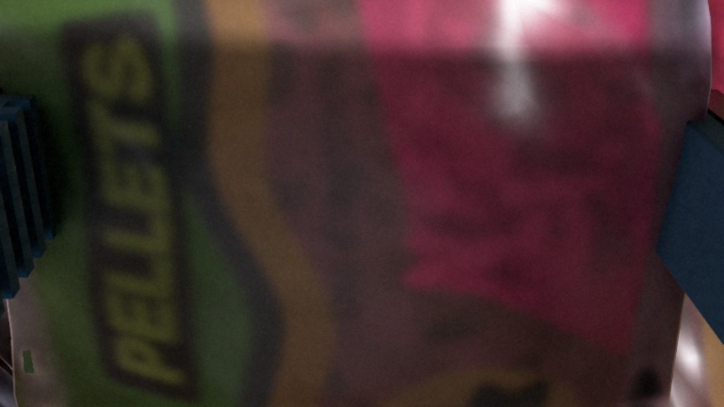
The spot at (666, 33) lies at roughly 3.0 in from the camera.
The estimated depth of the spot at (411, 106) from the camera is 2.9 in.
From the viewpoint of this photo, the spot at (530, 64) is 2.9 in away.
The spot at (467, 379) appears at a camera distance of 3.5 in.
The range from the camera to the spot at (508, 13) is 2.9 in.
